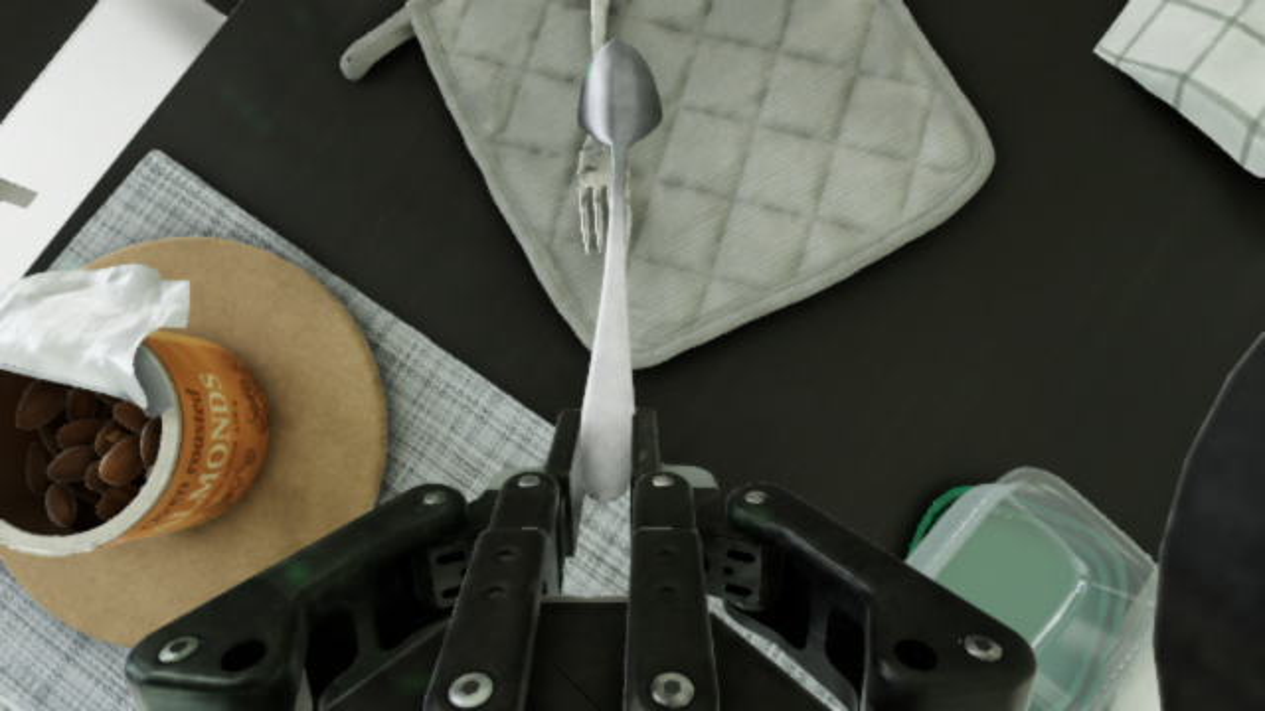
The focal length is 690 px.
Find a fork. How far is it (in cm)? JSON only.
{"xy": [601, 155], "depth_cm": 31.0}
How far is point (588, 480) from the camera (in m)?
0.167
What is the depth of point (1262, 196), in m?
0.318
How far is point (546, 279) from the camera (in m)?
0.306
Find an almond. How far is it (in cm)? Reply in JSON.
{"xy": [74, 439], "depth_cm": 26.4}
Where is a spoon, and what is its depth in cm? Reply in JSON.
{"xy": [617, 119], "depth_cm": 22.9}
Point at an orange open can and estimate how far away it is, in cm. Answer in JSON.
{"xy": [208, 407], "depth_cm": 26.2}
